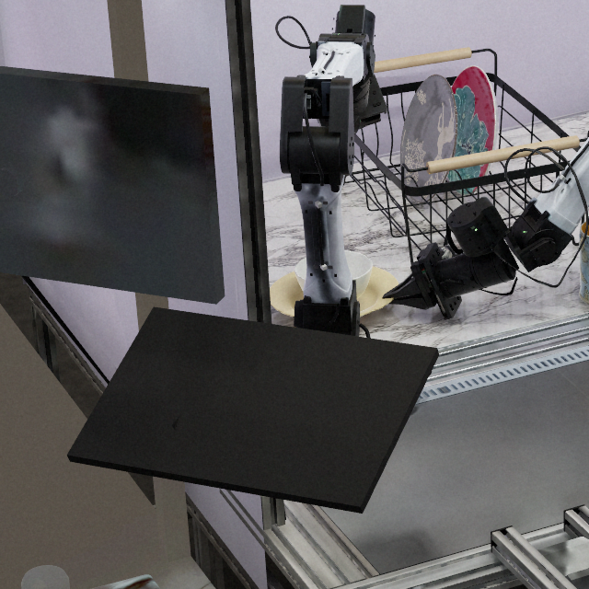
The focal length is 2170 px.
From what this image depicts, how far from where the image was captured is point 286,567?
2.692m

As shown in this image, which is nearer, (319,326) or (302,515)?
(302,515)

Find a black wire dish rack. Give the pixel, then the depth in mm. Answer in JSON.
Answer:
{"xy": [405, 63], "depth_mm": 3667}

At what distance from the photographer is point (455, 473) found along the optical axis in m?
2.829

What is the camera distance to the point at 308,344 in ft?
7.594

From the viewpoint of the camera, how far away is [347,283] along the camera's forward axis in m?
2.962

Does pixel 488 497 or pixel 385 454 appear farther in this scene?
pixel 488 497

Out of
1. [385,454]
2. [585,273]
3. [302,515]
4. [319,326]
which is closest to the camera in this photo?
[385,454]

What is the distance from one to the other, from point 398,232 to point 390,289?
0.276 m

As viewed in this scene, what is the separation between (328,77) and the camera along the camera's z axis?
285.6 centimetres

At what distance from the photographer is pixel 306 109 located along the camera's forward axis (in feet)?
9.196

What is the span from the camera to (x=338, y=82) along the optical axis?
282.9cm

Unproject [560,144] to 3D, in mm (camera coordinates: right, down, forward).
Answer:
(404, -229, 3304)

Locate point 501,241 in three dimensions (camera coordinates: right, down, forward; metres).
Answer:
(0.298, -0.076, 3.134)

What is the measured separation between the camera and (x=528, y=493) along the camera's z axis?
2773 millimetres

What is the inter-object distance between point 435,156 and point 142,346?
132.5 centimetres

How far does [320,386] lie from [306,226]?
0.655 meters

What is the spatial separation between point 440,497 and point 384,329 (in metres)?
0.483
